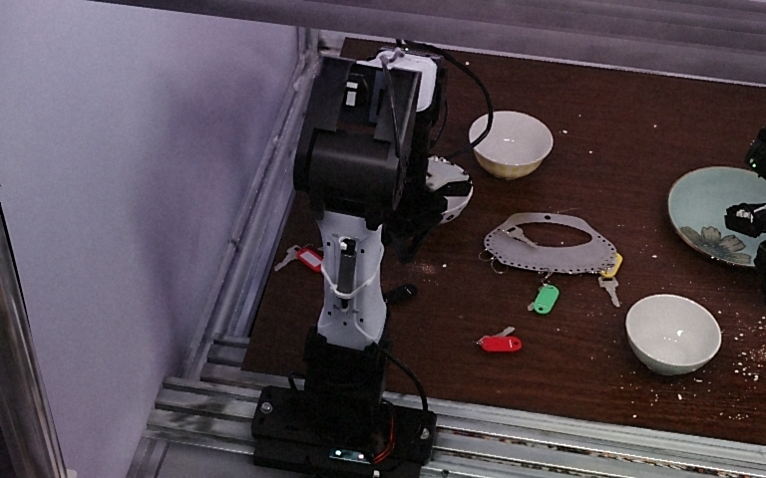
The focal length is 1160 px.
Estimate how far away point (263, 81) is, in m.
1.676
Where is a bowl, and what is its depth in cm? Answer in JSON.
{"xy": [528, 137], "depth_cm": 164.7}
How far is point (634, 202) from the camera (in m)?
1.603
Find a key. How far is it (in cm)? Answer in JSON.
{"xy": [507, 344], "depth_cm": 140.2}
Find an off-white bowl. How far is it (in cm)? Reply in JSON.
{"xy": [693, 336], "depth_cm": 139.4}
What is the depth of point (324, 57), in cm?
103.3
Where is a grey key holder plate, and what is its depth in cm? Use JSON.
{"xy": [543, 258], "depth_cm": 150.5}
